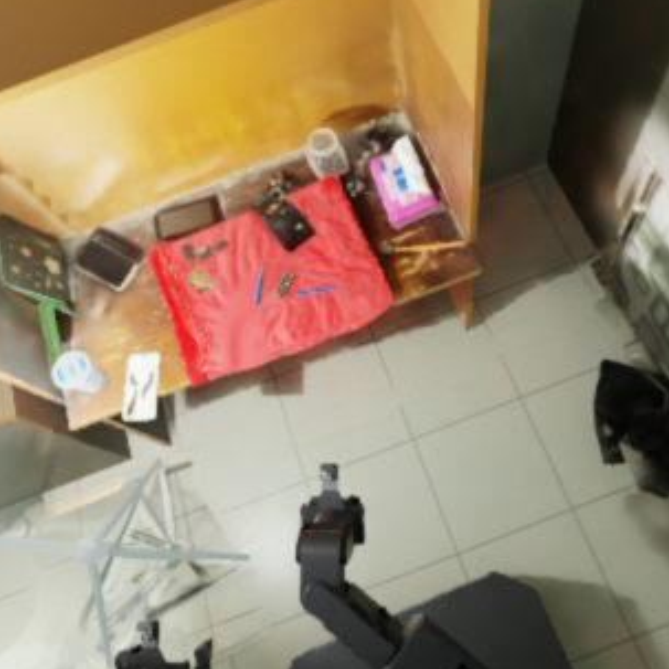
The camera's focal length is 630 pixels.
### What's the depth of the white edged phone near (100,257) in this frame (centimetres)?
143 centimeters

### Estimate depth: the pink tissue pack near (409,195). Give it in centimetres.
136 centimeters

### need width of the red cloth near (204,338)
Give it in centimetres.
45 centimeters

